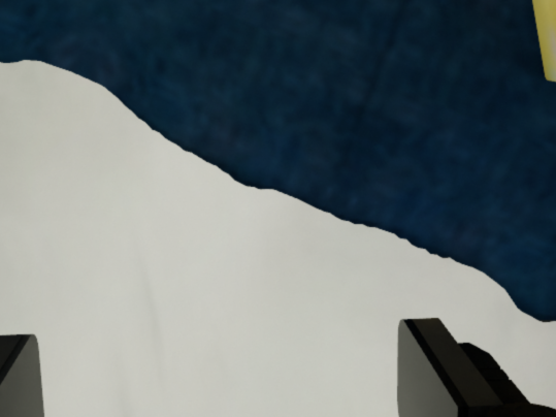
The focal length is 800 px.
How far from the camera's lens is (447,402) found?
12.0cm

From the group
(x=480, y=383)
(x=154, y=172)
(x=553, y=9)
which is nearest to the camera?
(x=480, y=383)

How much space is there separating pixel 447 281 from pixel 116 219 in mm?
118

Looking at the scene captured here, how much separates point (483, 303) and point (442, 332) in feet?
0.49

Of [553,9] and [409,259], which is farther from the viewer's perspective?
[409,259]

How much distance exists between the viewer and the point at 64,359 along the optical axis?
291mm

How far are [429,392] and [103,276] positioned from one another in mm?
178

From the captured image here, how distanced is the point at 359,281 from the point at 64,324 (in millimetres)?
107

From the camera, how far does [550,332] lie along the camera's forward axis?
28.5 cm

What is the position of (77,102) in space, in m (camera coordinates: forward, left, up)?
(0.275, 0.070, 0.037)

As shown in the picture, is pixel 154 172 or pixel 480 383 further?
pixel 154 172

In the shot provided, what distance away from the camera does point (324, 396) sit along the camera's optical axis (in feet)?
0.96

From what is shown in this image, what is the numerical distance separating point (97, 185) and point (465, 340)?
0.14 metres

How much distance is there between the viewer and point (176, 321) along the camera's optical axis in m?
0.28

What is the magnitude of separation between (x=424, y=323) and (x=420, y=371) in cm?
1.2

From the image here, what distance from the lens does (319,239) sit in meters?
0.28

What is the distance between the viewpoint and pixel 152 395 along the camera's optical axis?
29.0 cm

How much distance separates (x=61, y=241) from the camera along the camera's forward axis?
0.924 feet

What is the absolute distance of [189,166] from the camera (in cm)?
27.5

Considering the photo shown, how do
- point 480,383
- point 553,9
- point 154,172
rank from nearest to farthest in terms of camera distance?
point 480,383, point 553,9, point 154,172

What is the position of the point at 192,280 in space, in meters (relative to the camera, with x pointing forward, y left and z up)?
(0.282, 0.030, -0.025)

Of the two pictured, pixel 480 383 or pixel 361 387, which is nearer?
pixel 480 383

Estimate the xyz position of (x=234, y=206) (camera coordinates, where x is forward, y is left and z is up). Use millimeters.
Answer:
(277, 15, 1)
